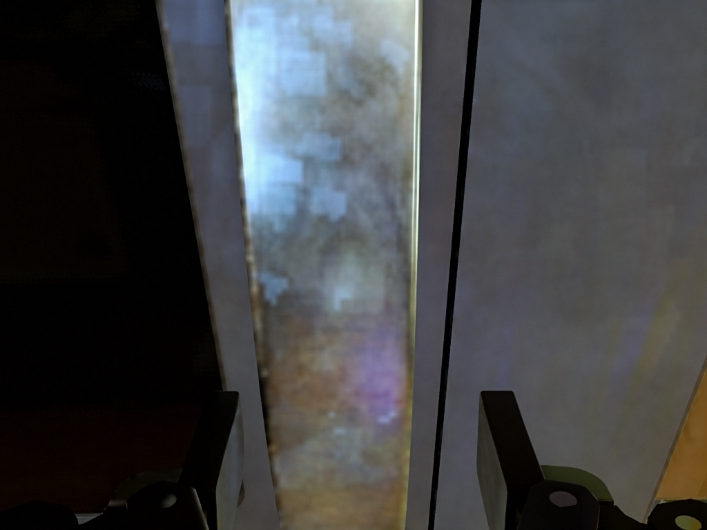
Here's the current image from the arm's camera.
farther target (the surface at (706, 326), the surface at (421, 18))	The surface at (706, 326)
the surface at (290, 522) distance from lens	20.5 centimetres
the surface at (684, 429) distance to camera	36.0 centimetres
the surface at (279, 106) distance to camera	13.2 centimetres
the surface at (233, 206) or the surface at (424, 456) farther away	The surface at (424, 456)
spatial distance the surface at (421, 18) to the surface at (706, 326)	13.1 centimetres
